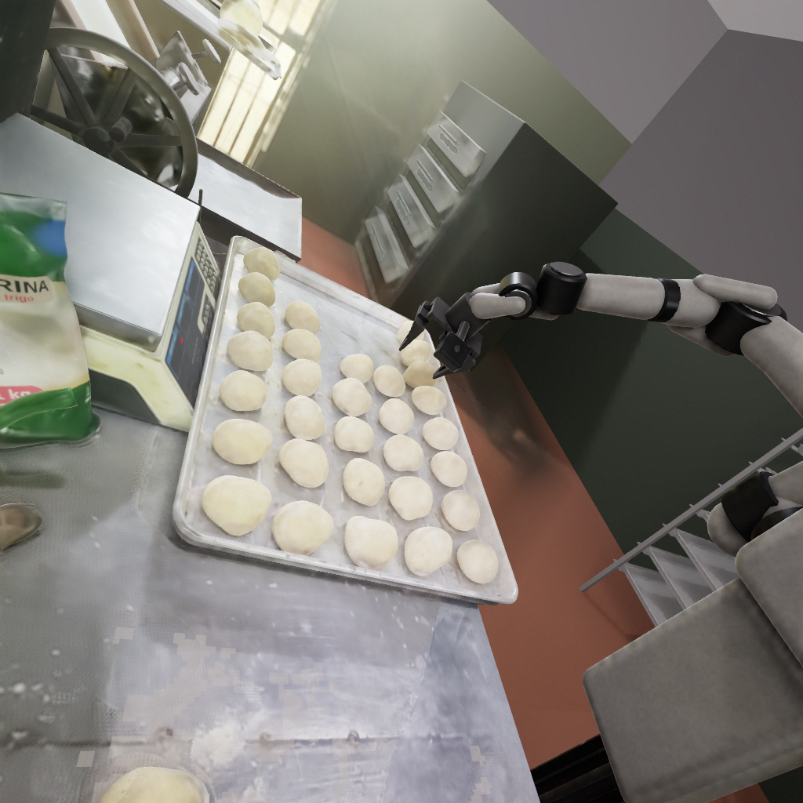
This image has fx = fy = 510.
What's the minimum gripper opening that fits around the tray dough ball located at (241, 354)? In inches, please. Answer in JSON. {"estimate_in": 2.5}
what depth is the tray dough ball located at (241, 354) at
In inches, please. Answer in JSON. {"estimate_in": 28.2}
